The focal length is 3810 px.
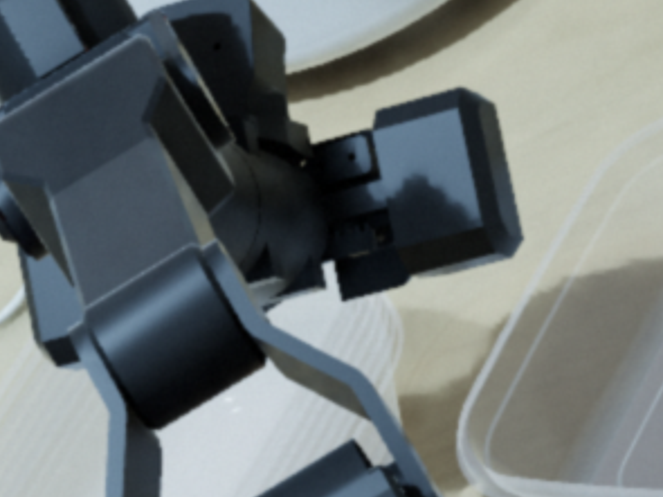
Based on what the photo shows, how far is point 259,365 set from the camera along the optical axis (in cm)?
105.6

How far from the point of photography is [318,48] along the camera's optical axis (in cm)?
168.8

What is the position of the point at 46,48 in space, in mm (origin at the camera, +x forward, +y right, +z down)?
(1281, -96, -67)

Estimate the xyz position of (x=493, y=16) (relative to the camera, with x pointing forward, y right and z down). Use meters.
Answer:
(1.708, 0.072, -0.104)

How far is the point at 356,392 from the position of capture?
1024 millimetres

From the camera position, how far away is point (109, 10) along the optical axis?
1.301 metres

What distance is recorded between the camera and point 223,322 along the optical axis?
1043 millimetres

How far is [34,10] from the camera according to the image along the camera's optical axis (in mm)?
1285

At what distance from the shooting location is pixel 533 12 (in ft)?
5.568

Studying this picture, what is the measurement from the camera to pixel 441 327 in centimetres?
157.0

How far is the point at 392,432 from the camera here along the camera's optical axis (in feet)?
3.339

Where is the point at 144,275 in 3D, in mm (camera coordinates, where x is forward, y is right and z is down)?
(1056, -52, 7)
